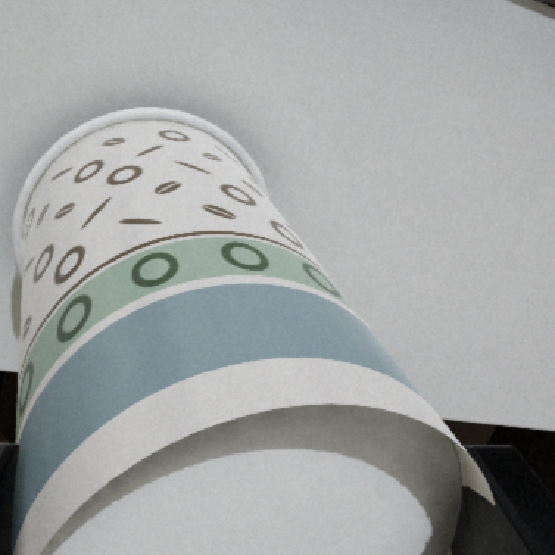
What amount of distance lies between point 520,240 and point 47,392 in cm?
19.4

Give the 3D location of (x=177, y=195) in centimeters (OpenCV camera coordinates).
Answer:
(-1.8, -1.5, 10.8)

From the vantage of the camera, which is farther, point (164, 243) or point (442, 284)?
point (442, 284)

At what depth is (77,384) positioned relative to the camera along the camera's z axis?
0.07 m

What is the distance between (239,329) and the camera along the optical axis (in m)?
0.07

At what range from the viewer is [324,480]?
75mm

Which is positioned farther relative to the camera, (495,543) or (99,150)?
(99,150)

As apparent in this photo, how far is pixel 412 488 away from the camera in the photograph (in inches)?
3.18

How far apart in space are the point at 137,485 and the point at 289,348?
0.02 metres

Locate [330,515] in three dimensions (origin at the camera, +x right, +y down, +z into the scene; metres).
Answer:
(0.006, 0.029, 0.078)

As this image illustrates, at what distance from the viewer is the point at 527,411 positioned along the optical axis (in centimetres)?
27.0

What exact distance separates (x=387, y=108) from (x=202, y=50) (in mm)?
61

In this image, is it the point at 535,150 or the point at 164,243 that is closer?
the point at 164,243

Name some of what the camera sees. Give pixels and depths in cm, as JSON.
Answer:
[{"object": "paper cup", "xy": [198, 511], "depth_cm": 7.1}]

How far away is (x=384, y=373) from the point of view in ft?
0.24

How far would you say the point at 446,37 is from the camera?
18.9cm

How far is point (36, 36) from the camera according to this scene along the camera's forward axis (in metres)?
0.15
